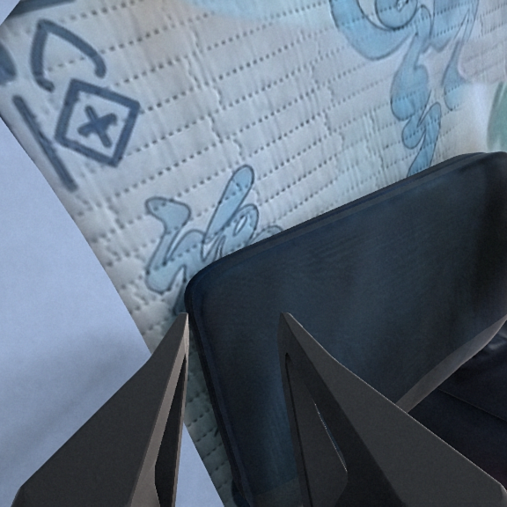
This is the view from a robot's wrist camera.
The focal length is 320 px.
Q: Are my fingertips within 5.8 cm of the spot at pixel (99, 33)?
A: no
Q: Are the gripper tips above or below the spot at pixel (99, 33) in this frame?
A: below
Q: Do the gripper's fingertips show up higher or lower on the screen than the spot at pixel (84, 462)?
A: higher
